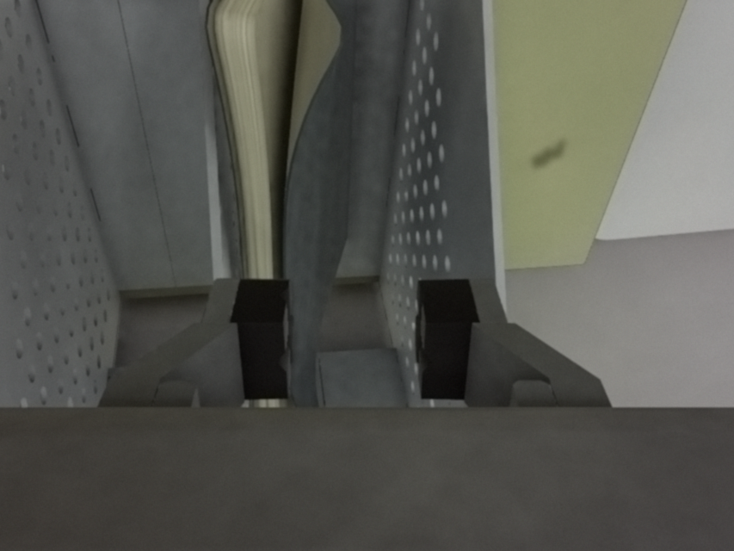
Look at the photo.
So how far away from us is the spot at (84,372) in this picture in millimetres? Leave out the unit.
353

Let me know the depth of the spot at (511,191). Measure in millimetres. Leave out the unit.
434

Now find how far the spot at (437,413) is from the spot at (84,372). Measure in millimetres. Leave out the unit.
297

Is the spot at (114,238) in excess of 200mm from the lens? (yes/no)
Yes

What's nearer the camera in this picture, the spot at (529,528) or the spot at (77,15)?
spot at (529,528)

